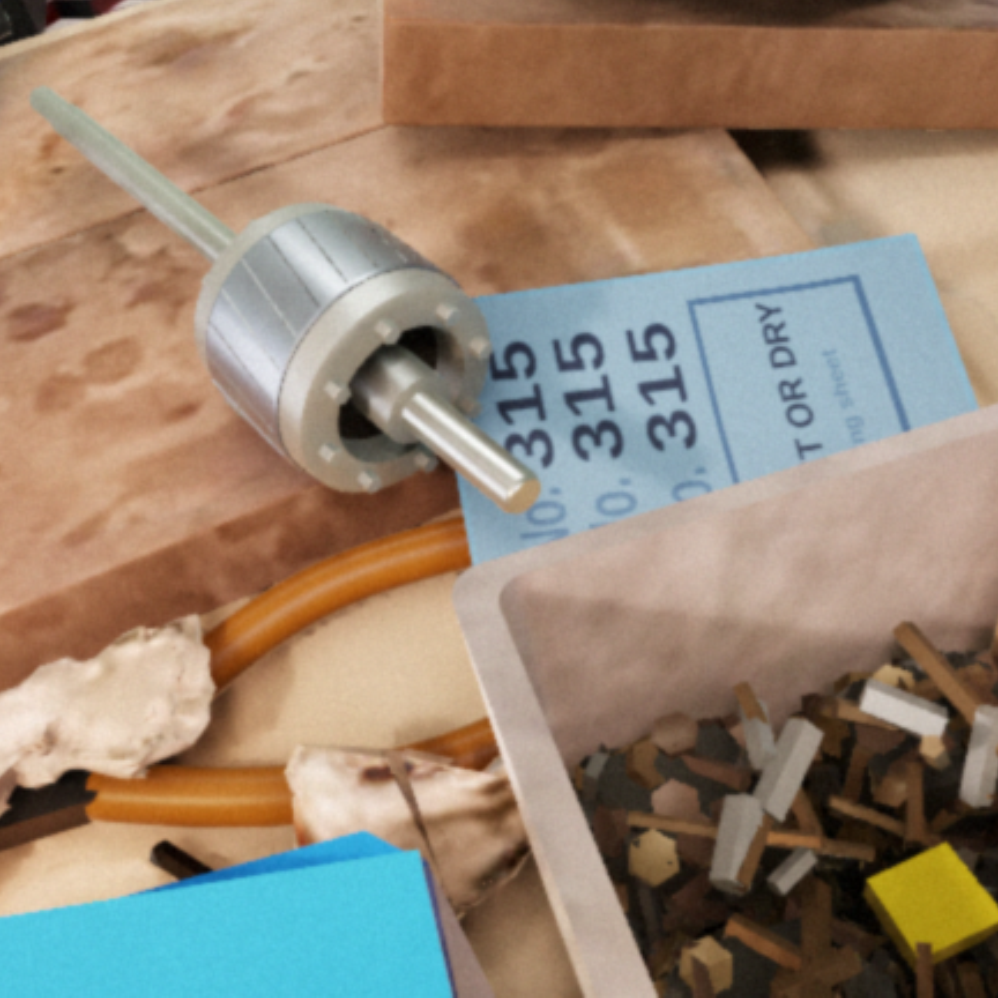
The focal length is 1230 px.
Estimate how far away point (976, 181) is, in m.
0.30
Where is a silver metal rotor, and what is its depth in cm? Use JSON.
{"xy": [273, 338], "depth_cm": 20.8}
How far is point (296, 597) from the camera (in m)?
0.24
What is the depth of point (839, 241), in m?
0.29
